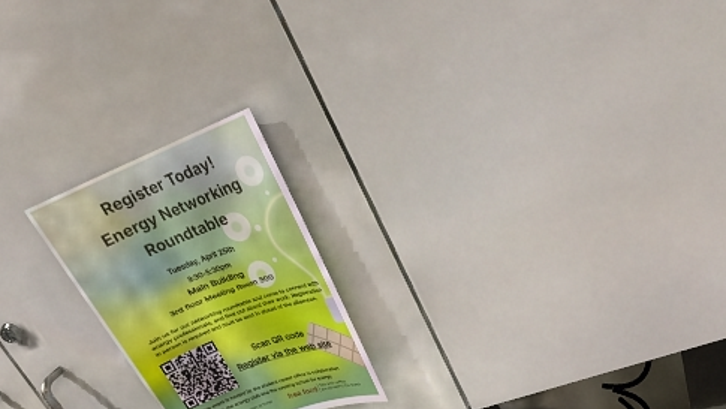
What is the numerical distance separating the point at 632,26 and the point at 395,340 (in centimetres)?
32.6

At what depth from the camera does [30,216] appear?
1.715 feet

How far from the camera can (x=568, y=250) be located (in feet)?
1.53

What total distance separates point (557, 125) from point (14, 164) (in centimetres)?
45.9

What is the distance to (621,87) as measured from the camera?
41.5 cm

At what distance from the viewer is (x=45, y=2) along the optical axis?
49.1 centimetres

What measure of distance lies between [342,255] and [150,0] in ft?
0.81

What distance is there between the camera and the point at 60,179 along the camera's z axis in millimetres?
544

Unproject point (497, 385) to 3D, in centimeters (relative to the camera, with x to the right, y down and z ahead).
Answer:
(12.7, 16.6, 52.4)

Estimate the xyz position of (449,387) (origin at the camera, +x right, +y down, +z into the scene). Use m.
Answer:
(0.084, 0.169, 0.535)

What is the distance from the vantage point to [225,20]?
1.525 ft

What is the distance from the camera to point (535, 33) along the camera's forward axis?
0.42 meters

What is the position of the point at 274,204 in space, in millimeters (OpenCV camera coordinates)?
(-68, 0, 497)

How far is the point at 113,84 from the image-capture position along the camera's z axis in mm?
503

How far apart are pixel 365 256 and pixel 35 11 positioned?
1.053 feet

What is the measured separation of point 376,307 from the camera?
1.714ft
